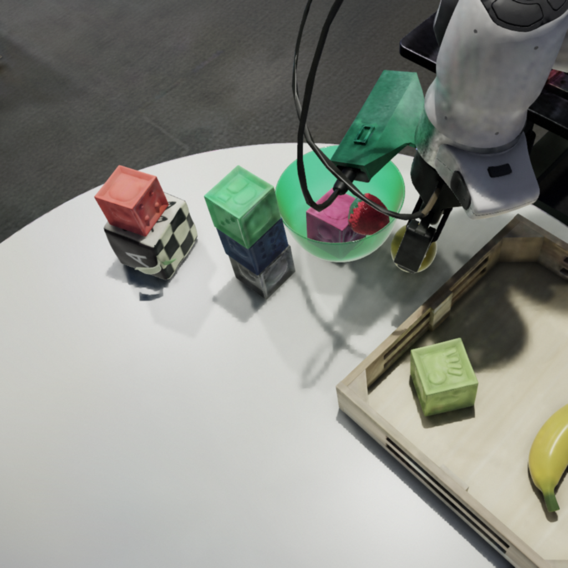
From the viewpoint of this photo, the grey block at (279, 265) is 31.8 inches away.
From the viewpoint of this photo, the point at (299, 82) is 84.3 inches away.
From the viewpoint of this photo, the blue block at (259, 255) is 30.3 inches away.
From the viewpoint of this photo, the yellow banana at (546, 451) is 25.5 inches away.
From the viewpoint of this photo, the light green block at (432, 365) is 27.1 inches away.
From the viewpoint of this photo, the red-orange block at (143, 211) is 31.1 inches away.
The straight-line distance between the light green block at (432, 365) and the grey block at (279, 265) is 8.7 inches.
